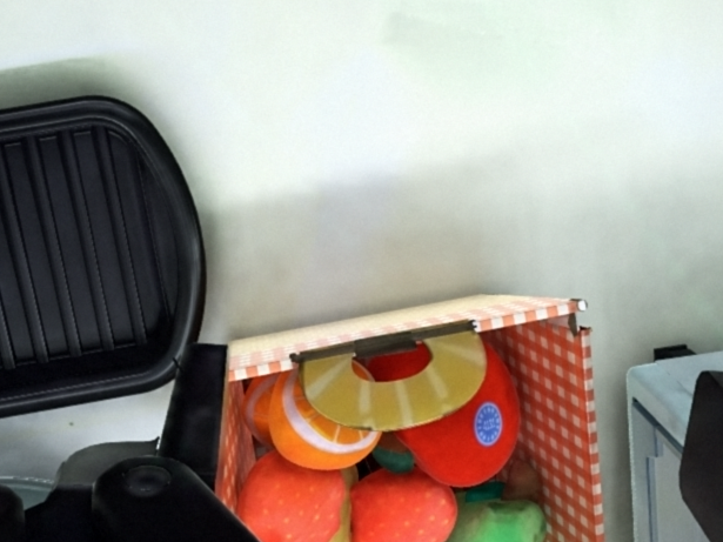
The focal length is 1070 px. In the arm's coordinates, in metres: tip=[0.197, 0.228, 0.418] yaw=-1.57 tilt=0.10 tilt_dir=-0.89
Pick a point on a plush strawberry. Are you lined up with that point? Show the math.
Plush strawberry: at (414, 512)
Going straight down, the gripper lands at: (274, 87)
Gap right in the image ≈ 0.075 m
Gap up in the image ≈ -0.194 m
Image right, in the arm's axes = (cos(yaw), sin(yaw)) = (cos(-1.57), sin(-1.57)) = (0.001, -1.000)
Image up, in the arm's axes = (-sin(yaw), cos(yaw)) = (1.000, 0.001)
Move = gap right * image right + gap up * image up = 0.075 * (0.001, -1.000) + (-0.194) * (1.000, 0.001) = (-0.194, -0.075) m
Target = tip + move = (0.197, 0.228) + (-0.194, -0.075) = (0.003, 0.153) m
Distance to move = sqrt((-0.194)^2 + (-0.075)^2) = 0.208 m
Lined up (within 0.02 m)? 0.208 >= 0.02, so no
